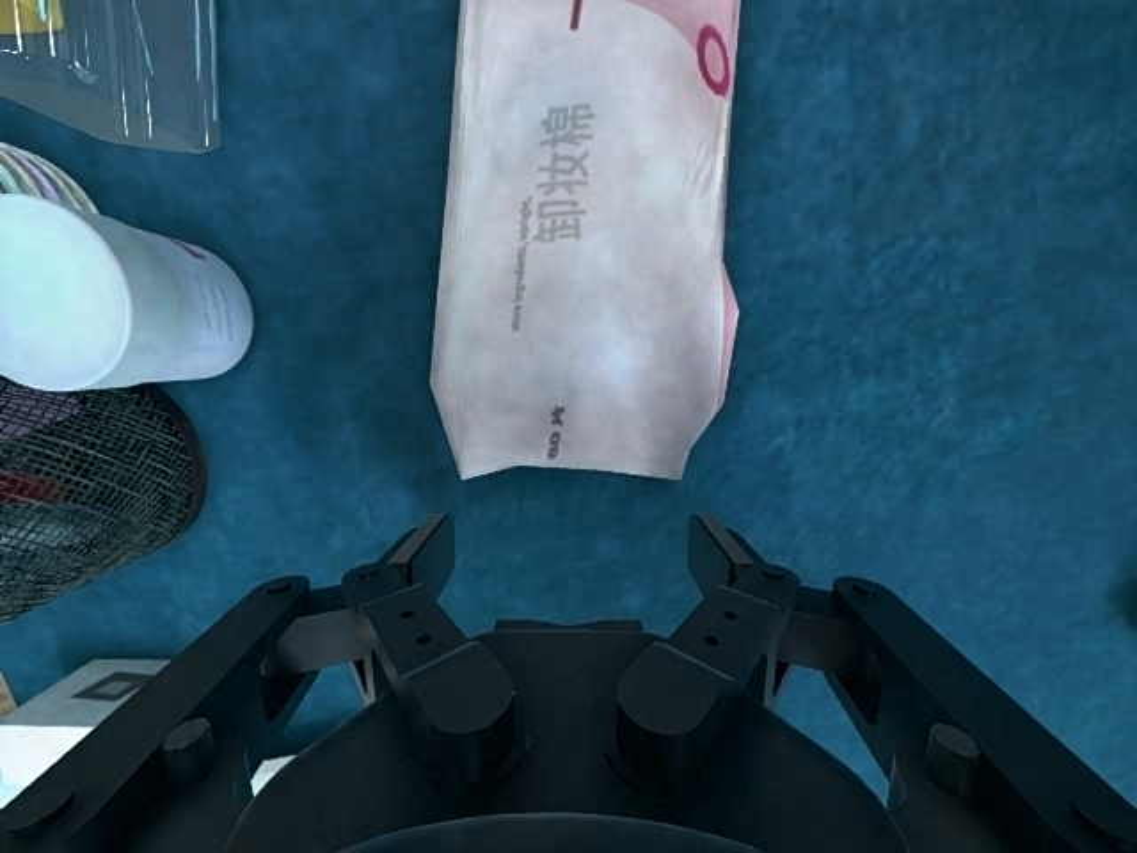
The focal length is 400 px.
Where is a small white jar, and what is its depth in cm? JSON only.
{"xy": [231, 317], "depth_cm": 14.5}
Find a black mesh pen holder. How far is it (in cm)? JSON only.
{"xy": [137, 486], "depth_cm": 14.1}
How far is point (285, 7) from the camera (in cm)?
13.8
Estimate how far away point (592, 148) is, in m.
0.12
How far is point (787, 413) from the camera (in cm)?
16.1
